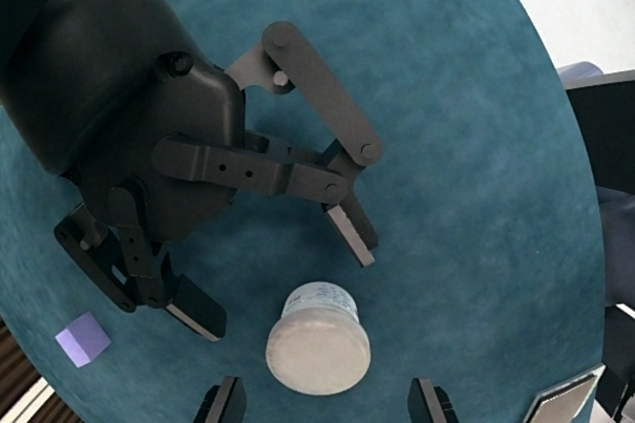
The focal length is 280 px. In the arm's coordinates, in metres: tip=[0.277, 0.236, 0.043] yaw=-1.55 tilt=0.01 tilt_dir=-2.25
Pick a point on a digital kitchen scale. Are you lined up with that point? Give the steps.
Digital kitchen scale: at (551, 406)
Where the gripper would land: (326, 368)
Gap right in the image ≈ 0.250 m
Gap up in the image ≈ -0.144 m
Image right, in the arm's axes = (cos(yaw), sin(yaw)) = (cos(-1.55), sin(-1.55)) = (0.021, -1.000)
Image up, in the arm's axes = (-sin(yaw), cos(yaw)) = (1.000, 0.021)
Move = gap right × image right + gap up × image up = 0.250 × (0.021, -1.000) + (-0.144) × (1.000, 0.021) = (-0.139, -0.253) m
New position = tip + move = (0.277, 0.236) + (-0.139, -0.253) = (0.138, -0.017) m
Distance to move = √((-0.139)² + (-0.253)²) = 0.289 m
Lined up (within 0.02 m)? 0.289 ≥ 0.02, so no
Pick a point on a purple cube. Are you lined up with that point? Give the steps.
Purple cube: at (84, 343)
Where the gripper would land: (326, 368)
Gap right in the image ≈ -0.211 m
Gap up in the image ≈ -0.037 m, ignoring height (the point only appears above the landing spot because of the viewpoint)
Image right, in the arm's axes = (cos(yaw), sin(yaw)) = (cos(-1.55), sin(-1.55)) = (0.021, -1.000)
Image up, in the arm's axes = (-sin(yaw), cos(yaw)) = (1.000, 0.021)
Move = gap right × image right + gap up × image up = -0.211 × (0.021, -1.000) + (-0.037) × (1.000, 0.021) = (-0.041, 0.210) m
New position = tip + move = (0.277, 0.236) + (-0.041, 0.210) = (0.236, 0.446) m
Distance to move = √((-0.041)² + 0.210²) = 0.214 m
Lined up (within 0.02 m)? 0.214 ≥ 0.02, so no
